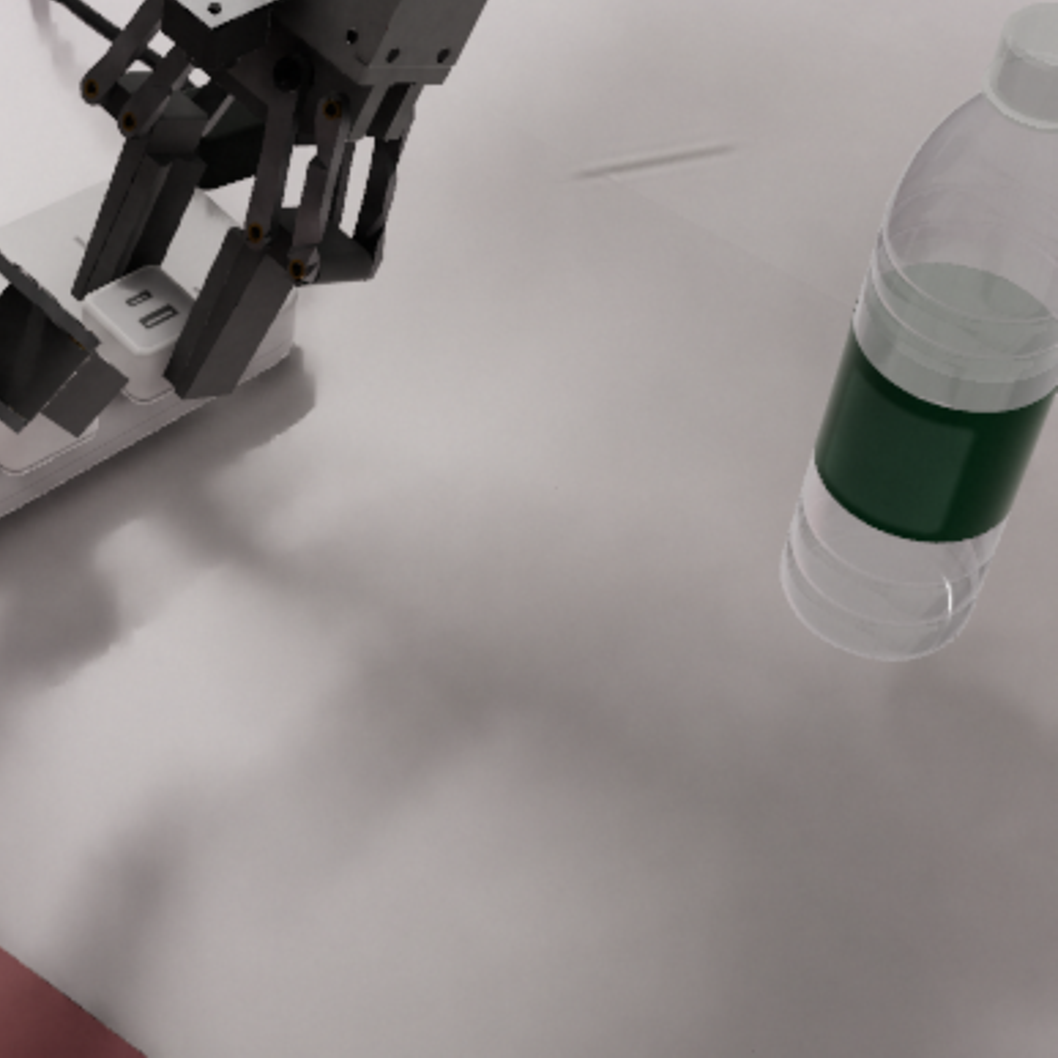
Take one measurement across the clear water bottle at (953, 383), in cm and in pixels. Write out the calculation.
True size ≈ 6.0 cm
Endpoints: (842, 349), (1049, 413)
Size in pixels = √((1049 - 842)² + (413 - 349)²) = 217 px
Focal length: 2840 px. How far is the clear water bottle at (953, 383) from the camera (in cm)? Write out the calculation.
Depth = focal length · true size / size in pixels = 2840 · 6.0 / 217 = 78.5 cm
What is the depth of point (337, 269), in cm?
84.3
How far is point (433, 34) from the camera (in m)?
0.819
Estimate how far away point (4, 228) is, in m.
0.951
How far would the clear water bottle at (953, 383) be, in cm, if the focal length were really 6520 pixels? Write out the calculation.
Depth = focal length · true size / size in pixels = 6520 · 6.0 / 217 = 180.3 cm
